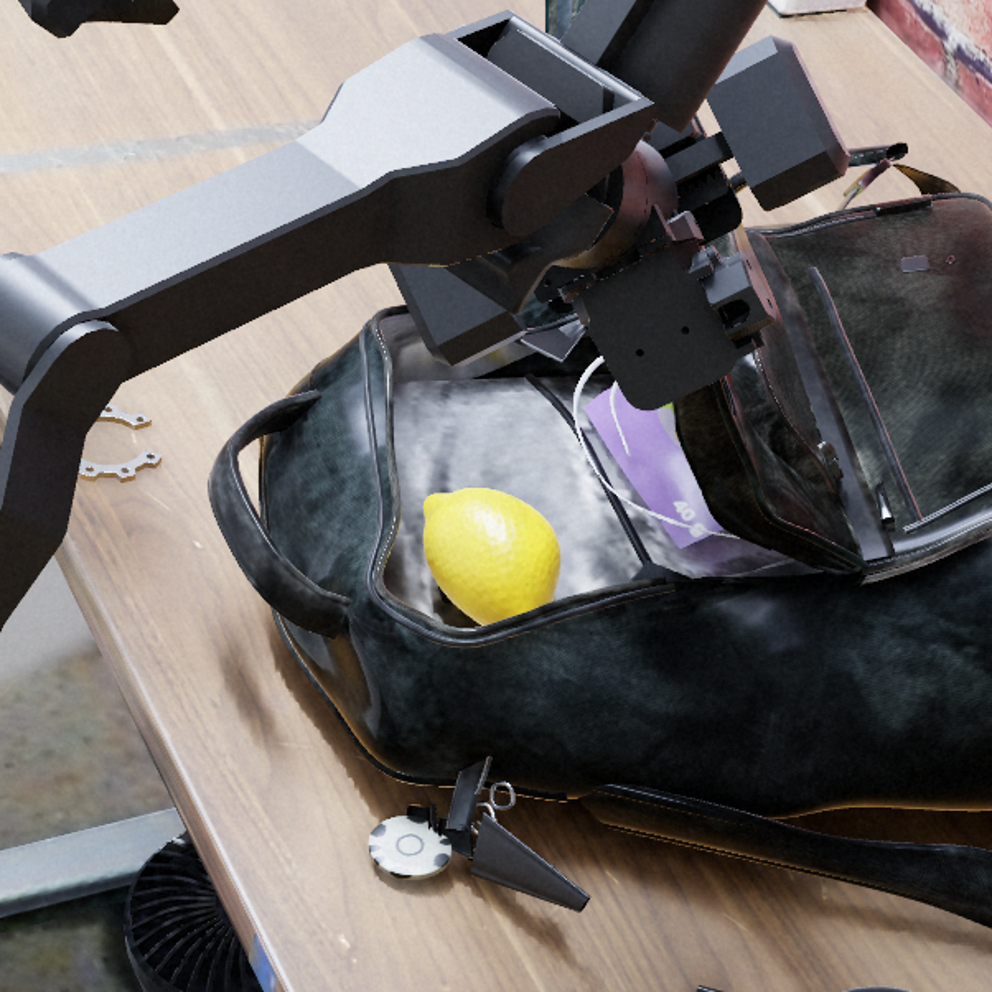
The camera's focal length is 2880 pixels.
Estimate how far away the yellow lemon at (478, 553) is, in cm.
139.6
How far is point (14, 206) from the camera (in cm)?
173.4
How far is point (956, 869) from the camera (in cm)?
132.4
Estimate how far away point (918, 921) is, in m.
1.35
